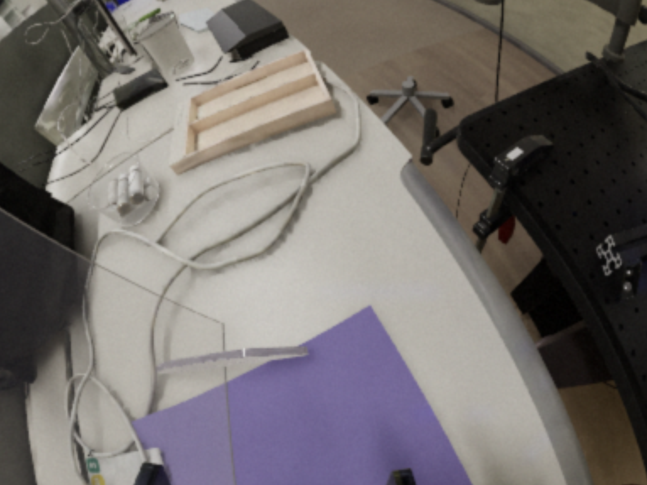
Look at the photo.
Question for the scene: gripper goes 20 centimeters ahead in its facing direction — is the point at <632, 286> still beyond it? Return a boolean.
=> false
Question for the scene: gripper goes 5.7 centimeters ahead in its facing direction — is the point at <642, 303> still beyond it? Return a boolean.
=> true
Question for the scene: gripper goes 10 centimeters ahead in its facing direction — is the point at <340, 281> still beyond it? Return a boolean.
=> true
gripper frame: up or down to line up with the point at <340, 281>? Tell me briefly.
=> Shift down.
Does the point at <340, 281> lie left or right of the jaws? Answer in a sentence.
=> Relative to my fingers, the point at <340, 281> is on my right.
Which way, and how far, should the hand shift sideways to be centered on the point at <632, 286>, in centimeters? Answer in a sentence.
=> Lining my fingers up with the point at <632, 286> takes a sideways move of 33.2 centimeters to the right.
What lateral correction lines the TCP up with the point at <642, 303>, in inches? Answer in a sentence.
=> Measured left/right from the fingertips, the point at <642, 303> sits 13.7 inches to the right.
